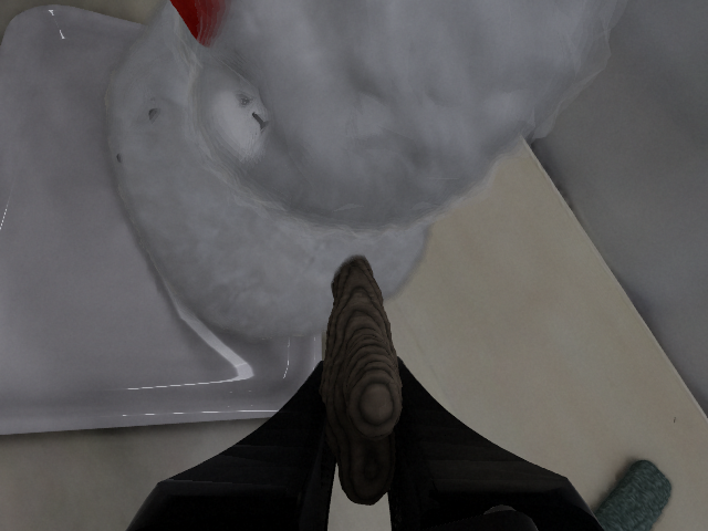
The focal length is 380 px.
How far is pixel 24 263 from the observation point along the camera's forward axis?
0.206 metres

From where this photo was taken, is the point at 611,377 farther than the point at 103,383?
Yes

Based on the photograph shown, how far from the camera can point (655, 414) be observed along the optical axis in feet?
1.115

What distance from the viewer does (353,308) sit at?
10.4cm

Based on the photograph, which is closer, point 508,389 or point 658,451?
point 508,389

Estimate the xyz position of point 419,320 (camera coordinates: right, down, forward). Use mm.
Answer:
(50, 41, 286)

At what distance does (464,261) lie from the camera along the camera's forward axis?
12.49 inches

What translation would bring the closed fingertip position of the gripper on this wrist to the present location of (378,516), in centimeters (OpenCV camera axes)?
(1.3, 11.7, 11.5)

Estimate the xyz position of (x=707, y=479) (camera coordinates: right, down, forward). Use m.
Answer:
(0.317, 0.192, 0.338)

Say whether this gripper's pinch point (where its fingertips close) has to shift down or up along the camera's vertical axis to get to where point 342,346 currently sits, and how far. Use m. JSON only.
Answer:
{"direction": "up", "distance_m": 0.018}

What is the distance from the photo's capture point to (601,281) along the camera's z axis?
0.368 meters

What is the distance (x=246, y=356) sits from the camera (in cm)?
23.1

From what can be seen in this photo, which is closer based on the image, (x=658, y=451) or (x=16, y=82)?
(x=16, y=82)

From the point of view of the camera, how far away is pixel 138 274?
0.224m

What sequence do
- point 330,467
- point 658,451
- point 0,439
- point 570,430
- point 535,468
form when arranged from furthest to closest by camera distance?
point 658,451 → point 570,430 → point 0,439 → point 330,467 → point 535,468

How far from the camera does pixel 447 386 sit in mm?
277

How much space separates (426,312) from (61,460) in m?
0.235

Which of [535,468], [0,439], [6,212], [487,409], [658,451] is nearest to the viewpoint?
[535,468]

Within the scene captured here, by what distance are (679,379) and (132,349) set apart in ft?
1.540

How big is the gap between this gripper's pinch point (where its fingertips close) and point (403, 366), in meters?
0.020

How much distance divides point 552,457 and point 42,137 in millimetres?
414

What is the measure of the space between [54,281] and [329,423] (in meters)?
0.202

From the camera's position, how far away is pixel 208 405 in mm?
209

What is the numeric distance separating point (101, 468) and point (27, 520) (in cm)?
3.4

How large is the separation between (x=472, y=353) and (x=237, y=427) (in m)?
0.178

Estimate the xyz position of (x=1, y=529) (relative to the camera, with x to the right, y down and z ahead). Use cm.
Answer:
(-16.4, 12.3, 17.6)

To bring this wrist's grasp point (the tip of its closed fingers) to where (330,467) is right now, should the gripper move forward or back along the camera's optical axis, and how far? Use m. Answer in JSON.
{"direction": "back", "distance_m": 0.020}
